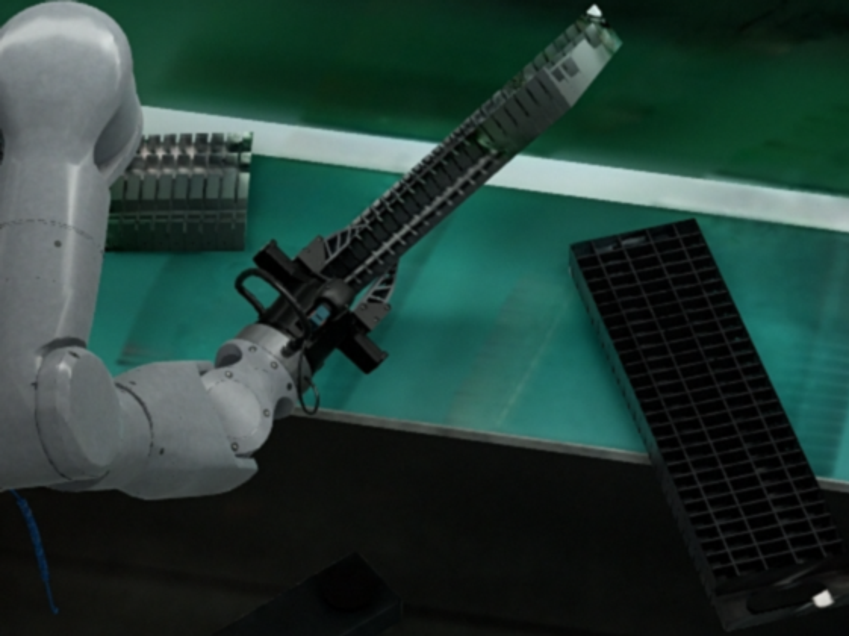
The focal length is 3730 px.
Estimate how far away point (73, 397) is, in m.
2.792
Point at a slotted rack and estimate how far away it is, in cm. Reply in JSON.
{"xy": [389, 243], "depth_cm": 323.0}
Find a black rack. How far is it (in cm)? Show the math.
Location: (742, 465)
Edge pixels: (646, 451), (777, 395)
Apparent size = √((777 - 646)² + (451 - 395)²) = 142 px
Physical size ≈ 13.3 cm
Depth = focal length · physical size / apparent size = 3730 · 13.3 / 142 = 349.4 cm
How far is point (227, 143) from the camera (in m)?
3.585
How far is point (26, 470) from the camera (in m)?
2.810
